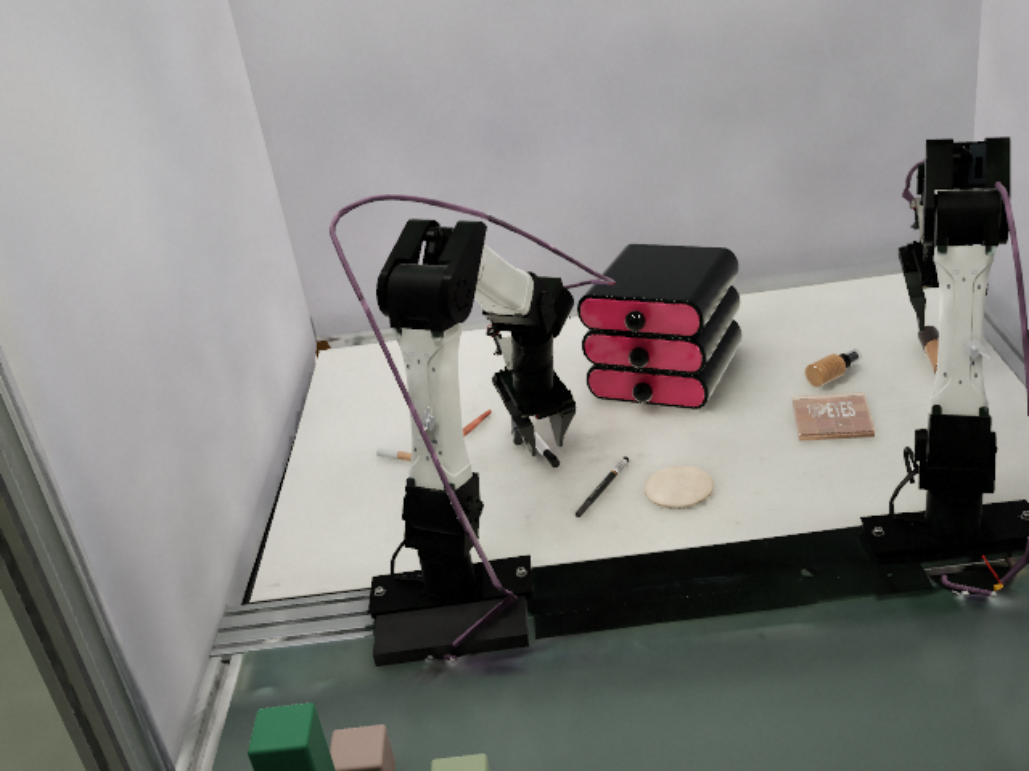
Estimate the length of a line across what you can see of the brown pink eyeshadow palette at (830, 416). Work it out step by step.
Real size ≈ 10.6 cm
Opposite edges: (794, 418), (871, 414)
Size in the image = √((871 - 794)² + (418 - 414)²) = 77 px
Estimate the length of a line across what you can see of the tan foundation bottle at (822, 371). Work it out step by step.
Real size ≈ 7.6 cm
Opposite edges: (805, 380), (849, 358)
Size in the image = √((849 - 805)² + (380 - 358)²) = 49 px
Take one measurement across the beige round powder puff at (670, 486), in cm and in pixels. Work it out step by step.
Real size ≈ 9.2 cm
Opposite edges: (645, 486), (713, 486)
Size in the image = 713 - 645 = 68 px
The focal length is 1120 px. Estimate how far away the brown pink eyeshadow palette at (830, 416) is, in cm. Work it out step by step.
Depth = focal length · real size / size in the image = 1120 · 10.6 / 77 = 154.2 cm
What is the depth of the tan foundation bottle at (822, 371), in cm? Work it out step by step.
Depth = focal length · real size / size in the image = 1120 · 7.6 / 49 = 173.7 cm
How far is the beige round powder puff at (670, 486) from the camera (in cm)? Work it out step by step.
Depth = focal length · real size / size in the image = 1120 · 9.2 / 68 = 151.5 cm
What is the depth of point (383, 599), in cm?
136.7
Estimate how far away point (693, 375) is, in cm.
166.3
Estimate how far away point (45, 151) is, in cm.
109.7
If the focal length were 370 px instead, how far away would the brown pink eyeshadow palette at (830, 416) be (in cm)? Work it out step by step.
Depth = focal length · real size / size in the image = 370 · 10.6 / 77 = 50.9 cm
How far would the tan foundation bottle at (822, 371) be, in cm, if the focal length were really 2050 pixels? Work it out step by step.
Depth = focal length · real size / size in the image = 2050 · 7.6 / 49 = 318.0 cm
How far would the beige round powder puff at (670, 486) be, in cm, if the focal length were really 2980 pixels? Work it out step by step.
Depth = focal length · real size / size in the image = 2980 · 9.2 / 68 = 403.2 cm
